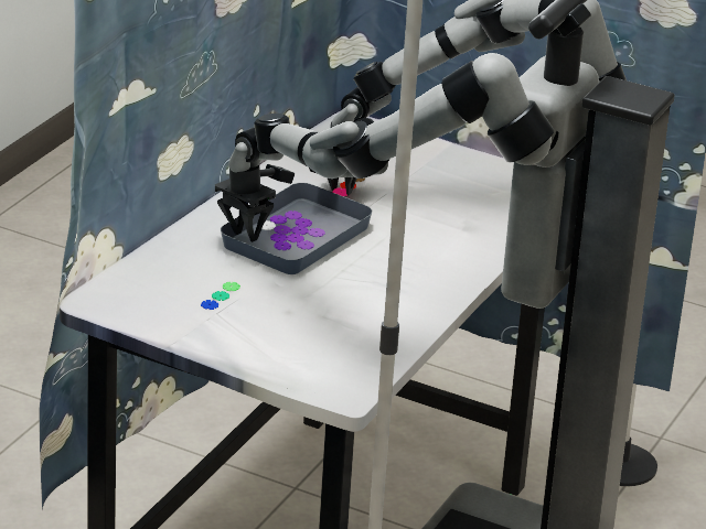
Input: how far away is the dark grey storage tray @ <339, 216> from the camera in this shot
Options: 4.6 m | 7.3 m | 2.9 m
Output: 4.6 m
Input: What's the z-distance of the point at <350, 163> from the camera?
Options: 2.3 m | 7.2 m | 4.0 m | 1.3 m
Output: 4.0 m
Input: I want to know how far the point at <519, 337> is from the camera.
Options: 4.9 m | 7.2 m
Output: 4.9 m
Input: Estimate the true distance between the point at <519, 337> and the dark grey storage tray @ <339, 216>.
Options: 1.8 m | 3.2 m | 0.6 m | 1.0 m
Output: 0.6 m
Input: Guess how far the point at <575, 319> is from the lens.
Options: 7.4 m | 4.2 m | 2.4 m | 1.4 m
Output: 4.2 m
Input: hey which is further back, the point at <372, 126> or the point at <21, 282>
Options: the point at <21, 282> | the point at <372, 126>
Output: the point at <21, 282>
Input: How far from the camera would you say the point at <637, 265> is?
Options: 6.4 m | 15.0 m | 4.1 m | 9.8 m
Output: 4.1 m
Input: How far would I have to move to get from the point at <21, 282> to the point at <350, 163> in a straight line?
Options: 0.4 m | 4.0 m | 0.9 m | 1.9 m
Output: 1.9 m
